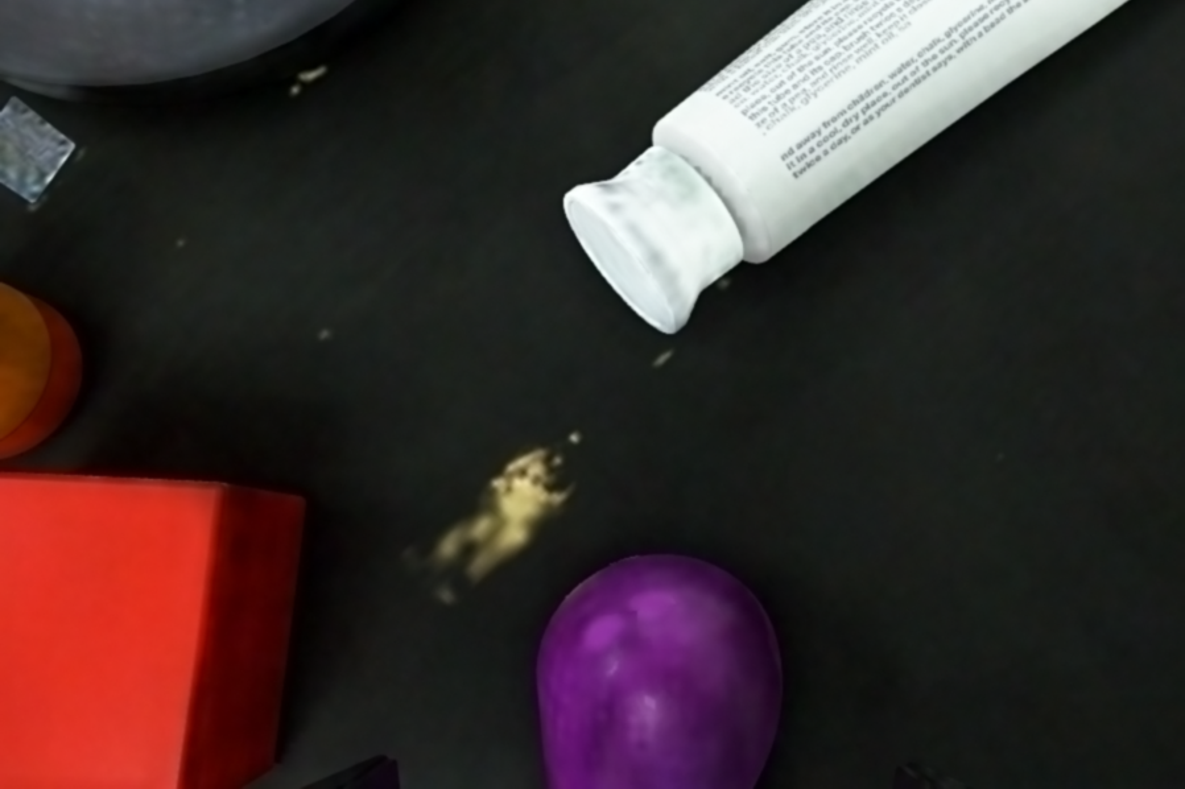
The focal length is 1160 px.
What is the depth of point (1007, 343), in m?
0.232
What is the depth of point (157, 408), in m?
0.225
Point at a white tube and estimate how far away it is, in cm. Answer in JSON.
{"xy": [899, 56], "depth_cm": 21.4}
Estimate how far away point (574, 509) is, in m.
0.223
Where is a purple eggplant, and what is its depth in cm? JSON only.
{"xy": [702, 644], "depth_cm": 18.3}
